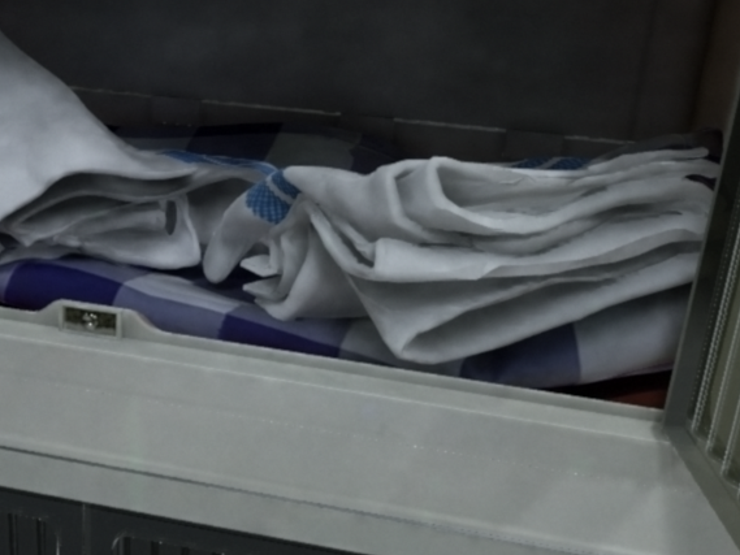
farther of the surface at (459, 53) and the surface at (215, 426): surface at (459, 53)
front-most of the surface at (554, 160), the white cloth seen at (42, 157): white cloth seen at (42, 157)
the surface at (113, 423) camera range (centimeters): 37.2
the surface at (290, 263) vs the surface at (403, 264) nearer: surface at (403, 264)
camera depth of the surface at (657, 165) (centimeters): 39.7
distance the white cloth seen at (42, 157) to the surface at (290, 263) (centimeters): 10.2
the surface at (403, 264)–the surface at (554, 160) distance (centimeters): 15.7
